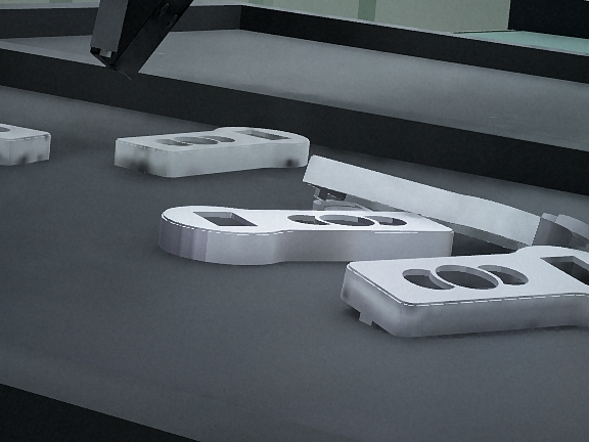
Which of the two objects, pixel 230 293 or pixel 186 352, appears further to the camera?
pixel 230 293

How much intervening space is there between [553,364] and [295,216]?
8.3cm

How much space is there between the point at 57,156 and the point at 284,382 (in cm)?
18.2

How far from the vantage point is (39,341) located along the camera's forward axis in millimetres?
266

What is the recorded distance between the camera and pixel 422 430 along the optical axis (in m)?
0.24

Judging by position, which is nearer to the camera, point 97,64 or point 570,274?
point 570,274

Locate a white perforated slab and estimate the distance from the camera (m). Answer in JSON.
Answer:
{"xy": [351, 183], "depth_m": 0.374}

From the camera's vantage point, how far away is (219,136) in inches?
17.51

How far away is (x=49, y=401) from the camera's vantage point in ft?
0.66

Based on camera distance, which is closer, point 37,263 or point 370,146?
point 37,263

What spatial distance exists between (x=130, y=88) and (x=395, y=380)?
267mm

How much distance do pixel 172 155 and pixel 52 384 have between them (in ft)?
0.69

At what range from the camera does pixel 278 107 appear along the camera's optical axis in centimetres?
49.5

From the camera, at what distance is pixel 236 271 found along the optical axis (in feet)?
1.07

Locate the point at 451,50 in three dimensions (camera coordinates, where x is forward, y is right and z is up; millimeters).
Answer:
(765, 66, 72)

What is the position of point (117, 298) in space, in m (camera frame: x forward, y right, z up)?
(0.297, -0.029, -0.013)

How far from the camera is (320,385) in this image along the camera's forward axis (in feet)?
0.85

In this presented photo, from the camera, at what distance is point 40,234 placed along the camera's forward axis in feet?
1.11
